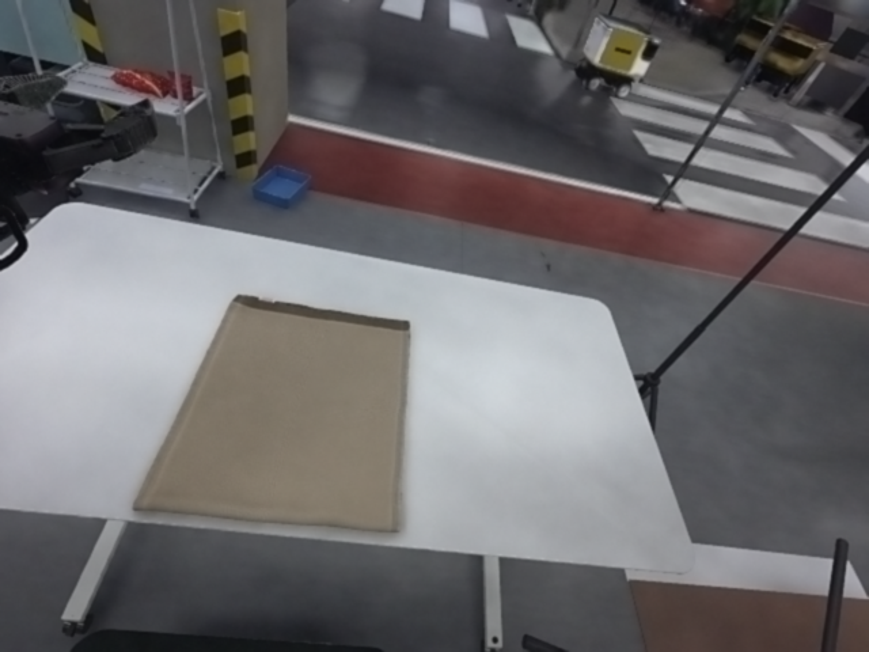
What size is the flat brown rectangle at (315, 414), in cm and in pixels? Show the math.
Actual span ≈ 33.2 cm
Opposite edges: (183, 402), (404, 423)
Apparent span = sqrt((404 - 183)^2 + (423 - 402)^2) = 222 px
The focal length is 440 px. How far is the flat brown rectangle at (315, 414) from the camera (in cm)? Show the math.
Distance = focal length * actual span / apparent span = 440 * 33.2 / 222 = 65.8 cm
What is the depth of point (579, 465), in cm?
74.0
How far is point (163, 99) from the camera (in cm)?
194.9
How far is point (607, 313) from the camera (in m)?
1.03
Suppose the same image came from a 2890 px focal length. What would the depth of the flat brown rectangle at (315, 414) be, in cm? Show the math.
Distance = focal length * actual span / apparent span = 2890 * 33.2 / 222 = 432.2 cm
